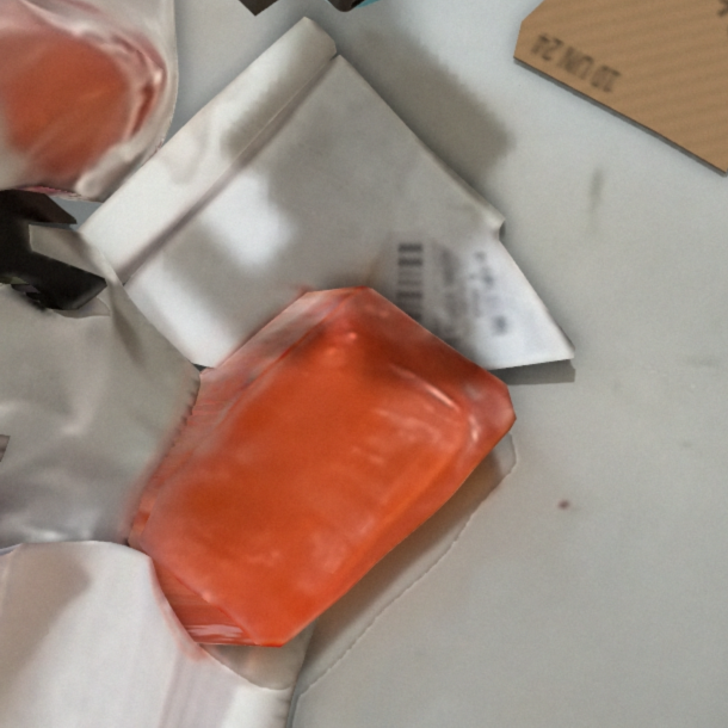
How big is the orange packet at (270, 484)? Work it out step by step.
Actual size ~ 17.9 cm
Opposite edges: (160, 584), (435, 336)
Size in the image = sqrt((435 - 160)**2 + (584 - 336)**2) = 370 px
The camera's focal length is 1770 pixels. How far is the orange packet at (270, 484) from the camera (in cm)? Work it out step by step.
Distance from the camera = focal length * actual size / size in the image = 1770 * 17.9 / 370 = 85.6 cm
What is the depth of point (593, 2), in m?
0.92
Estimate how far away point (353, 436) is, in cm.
84.8
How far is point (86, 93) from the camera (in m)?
0.88
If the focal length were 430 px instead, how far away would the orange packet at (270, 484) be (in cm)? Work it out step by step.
Distance from the camera = focal length * actual size / size in the image = 430 * 17.9 / 370 = 20.8 cm
